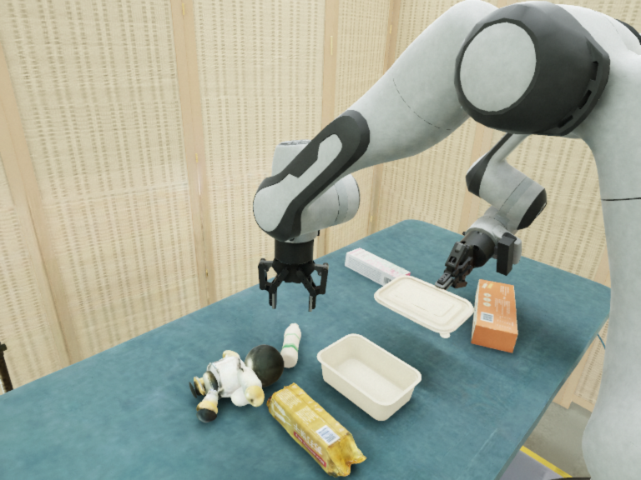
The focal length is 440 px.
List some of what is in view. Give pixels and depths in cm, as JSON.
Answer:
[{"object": "beige food container", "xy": [361, 375], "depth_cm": 88.7}, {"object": "beige rectangular container lid", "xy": [410, 302], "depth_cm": 90.1}, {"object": "toothpaste box", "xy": [357, 259], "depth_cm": 126.6}, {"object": "orange biscuit box", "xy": [495, 322], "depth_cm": 99.2}, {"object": "gold biscuit packet", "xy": [293, 413], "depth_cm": 72.9}]

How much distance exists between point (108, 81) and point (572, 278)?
1.473 metres

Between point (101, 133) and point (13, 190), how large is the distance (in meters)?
0.284

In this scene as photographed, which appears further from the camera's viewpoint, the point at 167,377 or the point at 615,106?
the point at 167,377

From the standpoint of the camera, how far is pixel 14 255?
130.6cm

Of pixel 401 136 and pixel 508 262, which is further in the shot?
pixel 508 262

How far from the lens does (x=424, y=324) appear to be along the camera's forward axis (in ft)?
2.783

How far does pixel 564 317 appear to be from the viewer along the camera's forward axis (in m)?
1.117

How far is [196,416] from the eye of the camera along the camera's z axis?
77.8cm

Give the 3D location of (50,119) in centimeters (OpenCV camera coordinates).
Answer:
(-75.1, -33.5, 122.7)

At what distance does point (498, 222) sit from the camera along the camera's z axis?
101.4 centimetres

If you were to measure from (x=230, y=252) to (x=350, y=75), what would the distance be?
0.838m

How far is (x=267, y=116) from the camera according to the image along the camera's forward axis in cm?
155.4

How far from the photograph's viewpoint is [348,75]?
1.709 metres

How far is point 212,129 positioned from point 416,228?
79.2 centimetres

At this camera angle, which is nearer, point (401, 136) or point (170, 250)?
point (401, 136)

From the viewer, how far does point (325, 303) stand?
1.123m

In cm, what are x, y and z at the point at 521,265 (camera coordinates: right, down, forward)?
(62.2, 7.9, 136.7)
